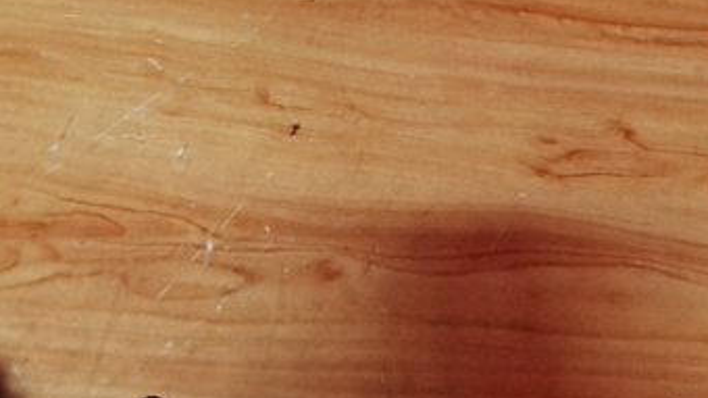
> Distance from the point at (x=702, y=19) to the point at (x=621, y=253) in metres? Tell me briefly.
Around 0.136 m.
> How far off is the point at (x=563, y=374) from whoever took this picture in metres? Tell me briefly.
I'd say 0.177 m.
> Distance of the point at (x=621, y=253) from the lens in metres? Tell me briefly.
Maybe 0.191 m.
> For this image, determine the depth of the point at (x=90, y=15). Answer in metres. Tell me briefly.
It's roughly 0.244 m from the lens.
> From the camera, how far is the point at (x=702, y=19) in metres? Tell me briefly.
About 0.230 m.
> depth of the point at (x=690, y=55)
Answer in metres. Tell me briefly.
About 0.223 m.
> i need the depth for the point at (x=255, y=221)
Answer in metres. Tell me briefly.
Looks like 0.203 m.
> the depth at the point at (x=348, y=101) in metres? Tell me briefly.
It's about 0.221 m away.
